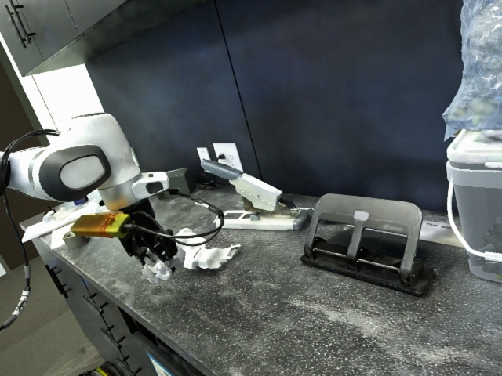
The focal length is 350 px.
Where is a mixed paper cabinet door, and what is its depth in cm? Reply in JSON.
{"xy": [155, 359], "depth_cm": 92.0}
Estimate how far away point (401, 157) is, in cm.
86.0
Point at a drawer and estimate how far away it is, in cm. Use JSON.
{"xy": [125, 350], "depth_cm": 123.0}
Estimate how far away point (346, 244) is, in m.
0.831
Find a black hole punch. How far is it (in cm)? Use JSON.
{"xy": [365, 266], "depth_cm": 69.1}
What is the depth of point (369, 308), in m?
0.626
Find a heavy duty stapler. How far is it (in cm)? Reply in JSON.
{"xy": [256, 216], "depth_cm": 101.3}
